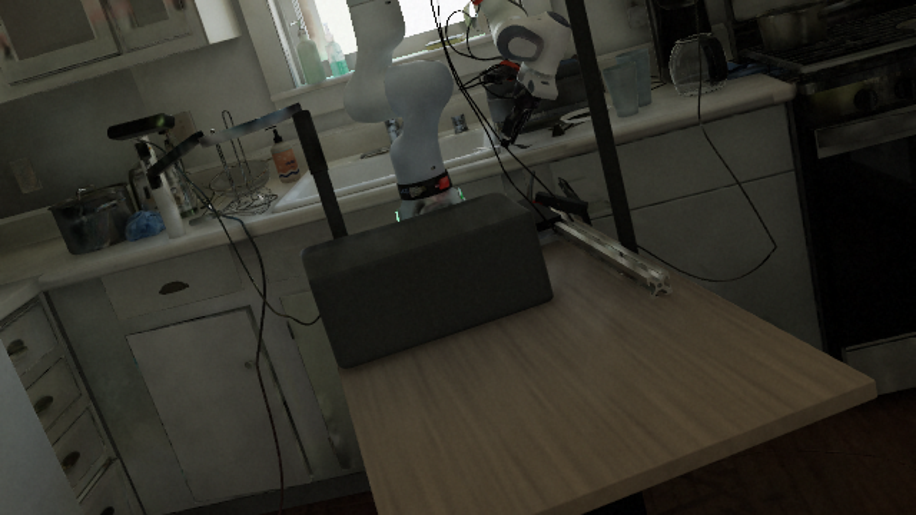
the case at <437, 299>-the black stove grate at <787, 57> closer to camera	The case.
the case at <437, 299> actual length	0.40 m.
